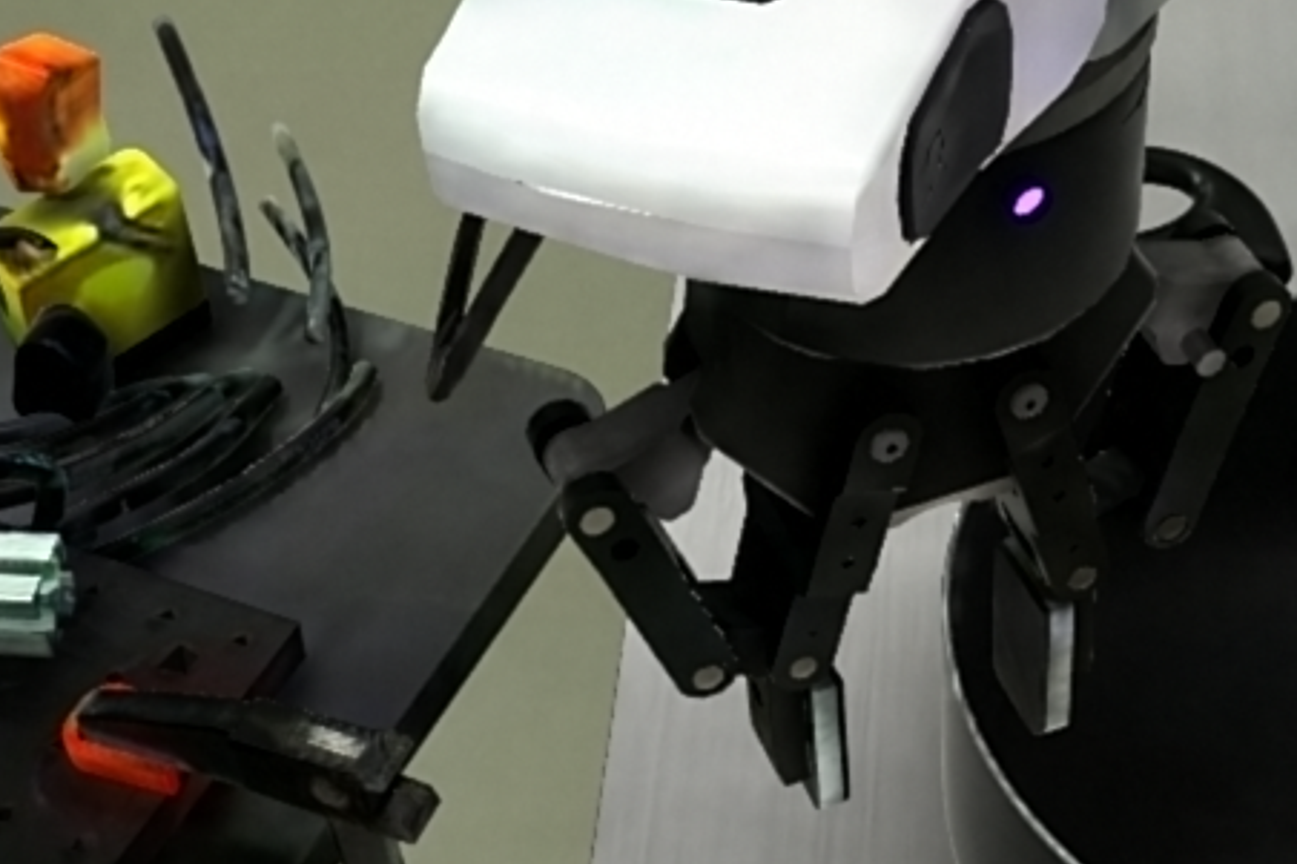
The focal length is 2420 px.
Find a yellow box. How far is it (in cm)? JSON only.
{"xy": [113, 262], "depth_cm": 75.6}
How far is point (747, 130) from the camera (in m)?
0.286
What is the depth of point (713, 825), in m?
0.686
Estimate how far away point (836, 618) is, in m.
0.431
